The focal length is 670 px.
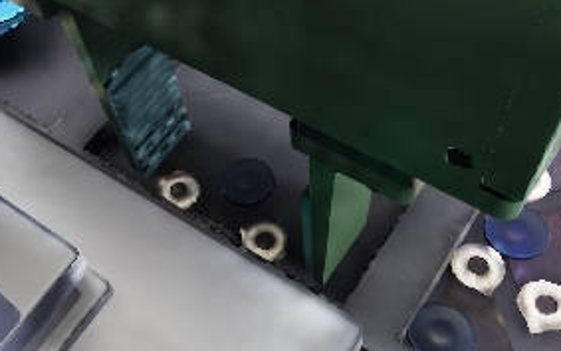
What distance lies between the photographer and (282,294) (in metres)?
0.112

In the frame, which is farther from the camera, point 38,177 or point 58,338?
point 38,177

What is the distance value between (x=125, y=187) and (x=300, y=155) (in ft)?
0.350

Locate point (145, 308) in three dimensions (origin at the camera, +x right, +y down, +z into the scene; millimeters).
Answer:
(-23, 22, 111)

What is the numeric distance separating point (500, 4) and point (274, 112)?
16.1 cm

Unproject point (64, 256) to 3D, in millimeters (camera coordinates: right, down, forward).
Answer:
(-32, 12, 97)

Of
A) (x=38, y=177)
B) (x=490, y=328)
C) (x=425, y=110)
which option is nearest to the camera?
(x=425, y=110)

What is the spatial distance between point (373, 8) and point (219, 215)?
0.442ft

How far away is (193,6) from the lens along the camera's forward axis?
110 millimetres

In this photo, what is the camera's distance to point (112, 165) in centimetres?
21.7

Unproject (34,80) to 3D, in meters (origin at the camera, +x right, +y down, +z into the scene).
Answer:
(-0.095, -0.037, 0.249)

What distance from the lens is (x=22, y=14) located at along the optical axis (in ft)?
0.782

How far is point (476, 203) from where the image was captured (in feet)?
0.348

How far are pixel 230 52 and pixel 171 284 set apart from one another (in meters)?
0.041

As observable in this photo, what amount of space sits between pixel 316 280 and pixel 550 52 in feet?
0.436

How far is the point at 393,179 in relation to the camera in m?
0.120

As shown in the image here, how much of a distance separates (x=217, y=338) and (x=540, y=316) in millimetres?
114

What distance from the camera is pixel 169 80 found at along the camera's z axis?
0.686 ft

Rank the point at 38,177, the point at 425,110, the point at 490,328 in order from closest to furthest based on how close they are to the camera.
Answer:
the point at 425,110
the point at 38,177
the point at 490,328

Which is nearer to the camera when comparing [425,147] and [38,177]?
[425,147]

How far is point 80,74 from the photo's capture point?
9.82 inches

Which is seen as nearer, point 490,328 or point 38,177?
point 38,177

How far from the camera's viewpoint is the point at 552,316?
7.48 inches
